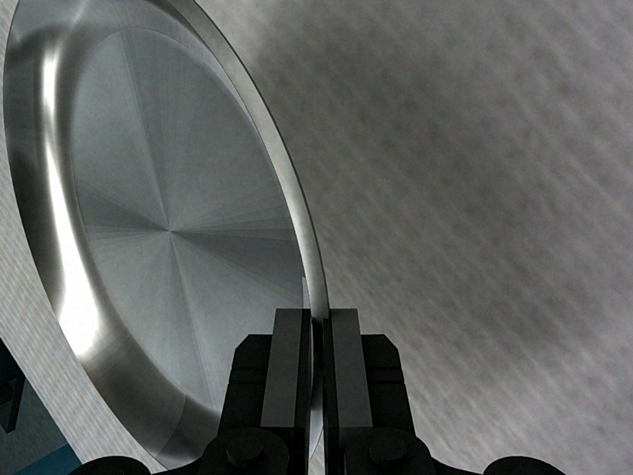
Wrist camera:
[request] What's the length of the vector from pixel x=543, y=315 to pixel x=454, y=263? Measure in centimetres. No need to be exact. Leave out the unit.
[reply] 3
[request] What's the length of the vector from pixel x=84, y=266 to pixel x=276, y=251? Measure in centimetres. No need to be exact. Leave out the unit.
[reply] 10
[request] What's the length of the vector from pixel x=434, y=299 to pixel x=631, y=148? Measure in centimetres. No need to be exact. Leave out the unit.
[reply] 8
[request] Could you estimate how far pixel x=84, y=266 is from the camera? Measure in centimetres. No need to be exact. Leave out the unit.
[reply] 24
